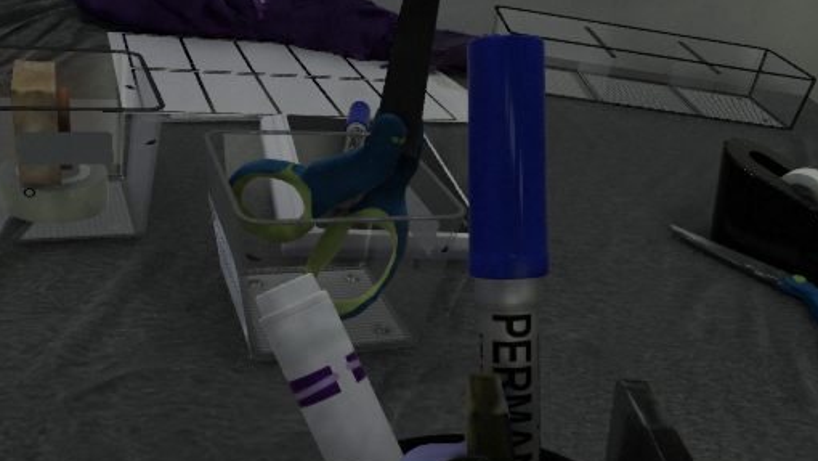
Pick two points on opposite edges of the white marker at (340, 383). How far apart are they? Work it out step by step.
Actual size ≈ 1.4 cm
Opposite edges: (298, 404), (365, 372)
Size in the image = √((365 − 298)² + (404 − 372)²) = 74 px
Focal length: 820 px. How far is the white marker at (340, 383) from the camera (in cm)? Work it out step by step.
Distance from the camera = focal length × actual size / size in the image = 820 × 1.4 / 74 = 15.5 cm
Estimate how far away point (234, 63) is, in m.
0.74
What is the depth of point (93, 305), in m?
0.39
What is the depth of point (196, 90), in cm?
66.1
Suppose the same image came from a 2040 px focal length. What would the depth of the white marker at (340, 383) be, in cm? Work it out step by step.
Distance from the camera = focal length × actual size / size in the image = 2040 × 1.4 / 74 = 38.6 cm
